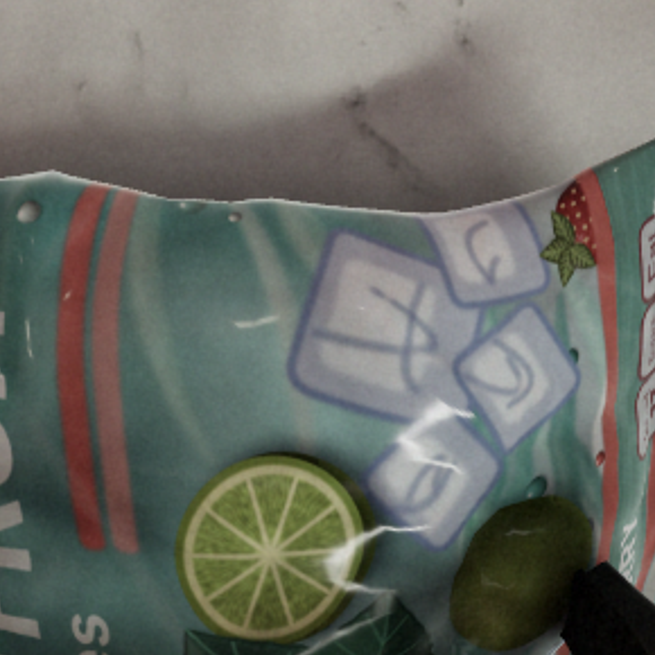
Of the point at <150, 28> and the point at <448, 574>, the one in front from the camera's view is the point at <448, 574>.
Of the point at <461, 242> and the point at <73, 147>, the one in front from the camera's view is the point at <461, 242>.
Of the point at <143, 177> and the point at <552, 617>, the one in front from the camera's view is the point at <552, 617>.
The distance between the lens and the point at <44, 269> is 5.7 centimeters.
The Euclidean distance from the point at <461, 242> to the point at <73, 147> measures 6.6 centimeters.
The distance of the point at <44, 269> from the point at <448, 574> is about 5.1 centimeters.
